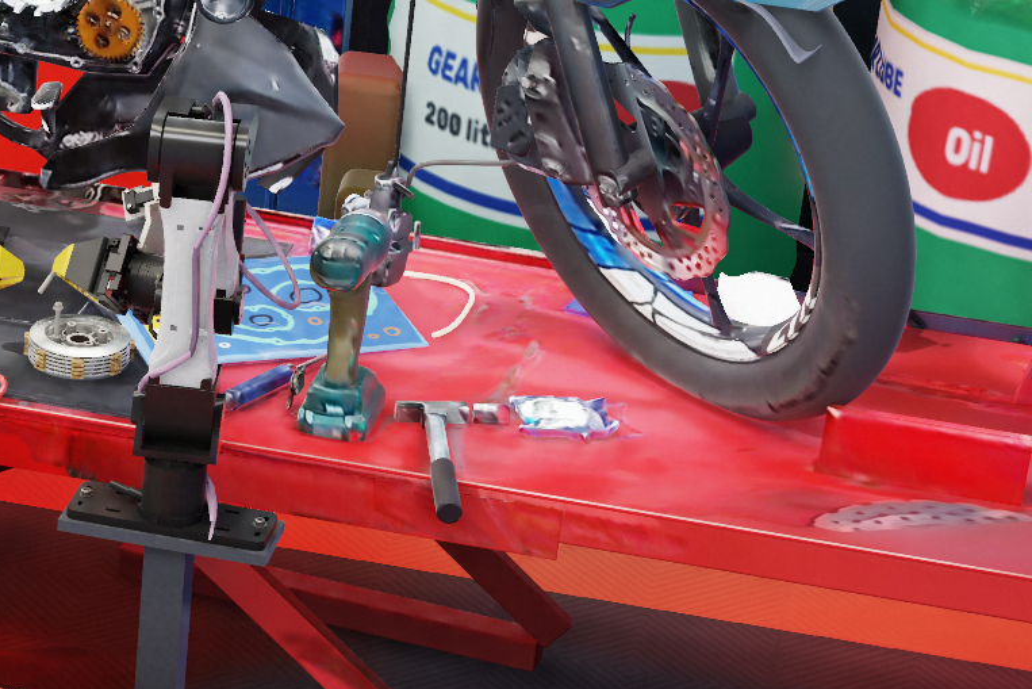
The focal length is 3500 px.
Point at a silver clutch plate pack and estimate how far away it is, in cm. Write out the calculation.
Position in the image: (83, 337)
Edges: (24, 347), (133, 347)
Span in pixels = 133 - 24 = 109 px
True span ≈ 11.7 cm
Depth = focal length × true span / span in pixels = 3500 × 11.7 / 109 = 375.7 cm
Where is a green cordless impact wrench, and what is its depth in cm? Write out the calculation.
Position in the image: (334, 404)
Edges: (338, 439), (358, 209)
Span in pixels = √((358 - 338)² + (439 - 209)²) = 231 px
True span ≈ 23.7 cm
Depth = focal length × true span / span in pixels = 3500 × 23.7 / 231 = 359.1 cm
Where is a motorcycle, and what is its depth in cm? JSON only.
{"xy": [587, 228], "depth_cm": 384.3}
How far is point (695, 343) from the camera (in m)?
3.766
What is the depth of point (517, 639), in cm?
423.9
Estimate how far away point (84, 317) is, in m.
3.781
